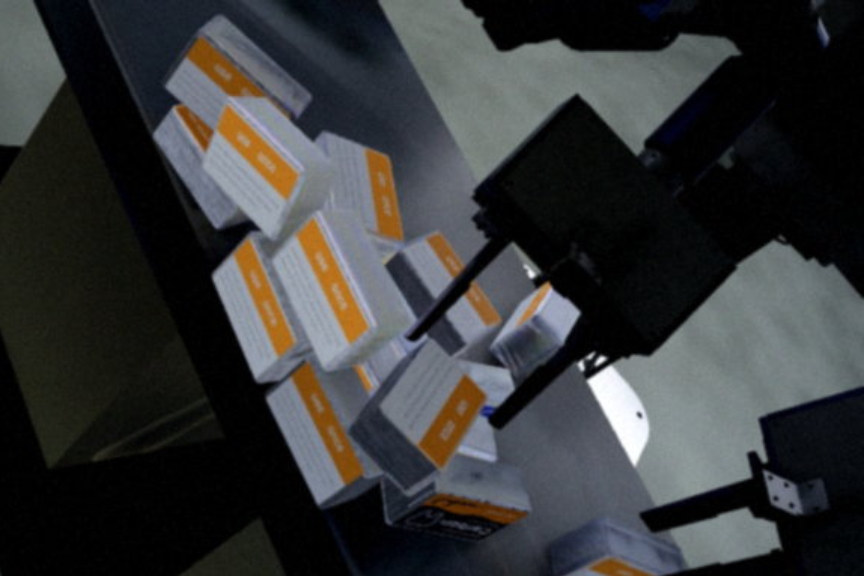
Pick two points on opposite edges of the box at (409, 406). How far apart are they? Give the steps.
Real span: about 6.5 cm
Edges: (384, 381), (455, 453)
Span in pixels = sqrt((455 - 384)^2 + (453 - 381)^2) = 101 px
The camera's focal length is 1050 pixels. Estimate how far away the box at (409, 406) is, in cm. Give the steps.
Depth = focal length * real span / span in pixels = 1050 * 6.5 / 101 = 67.6 cm
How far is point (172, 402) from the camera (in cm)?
99.3
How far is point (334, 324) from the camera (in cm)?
64.4
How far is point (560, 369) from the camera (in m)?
0.677
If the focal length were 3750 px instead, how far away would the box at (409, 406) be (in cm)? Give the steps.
Depth = focal length * real span / span in pixels = 3750 * 6.5 / 101 = 241.3 cm
